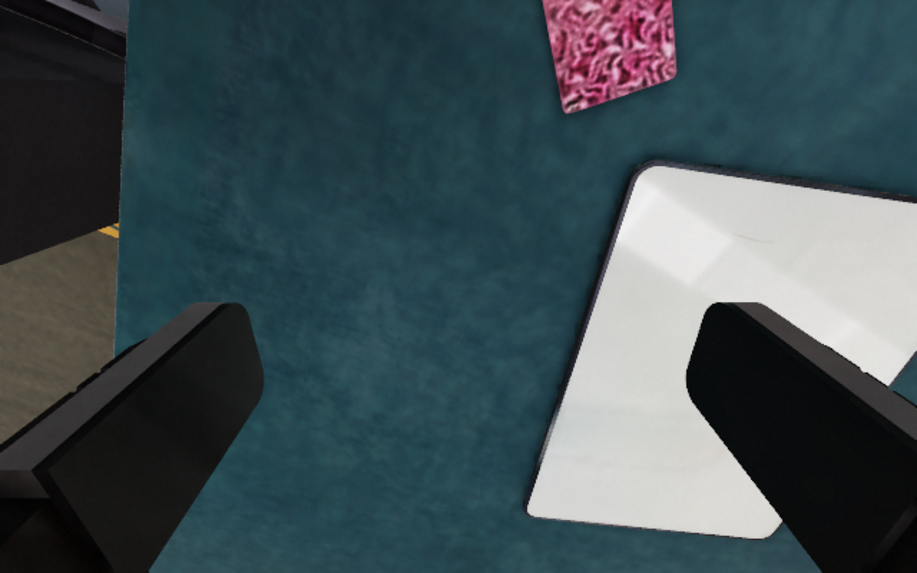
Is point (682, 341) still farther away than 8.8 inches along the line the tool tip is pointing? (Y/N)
N
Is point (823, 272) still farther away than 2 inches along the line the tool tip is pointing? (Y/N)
Y
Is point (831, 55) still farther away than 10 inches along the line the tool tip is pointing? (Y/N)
N
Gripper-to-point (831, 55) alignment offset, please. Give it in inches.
7 to the right / 2 up
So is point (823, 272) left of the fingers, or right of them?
right
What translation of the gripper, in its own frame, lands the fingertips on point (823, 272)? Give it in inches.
9 to the right / 2 down / 6 forward
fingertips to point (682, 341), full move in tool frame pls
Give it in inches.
6 to the right / 4 down / 6 forward
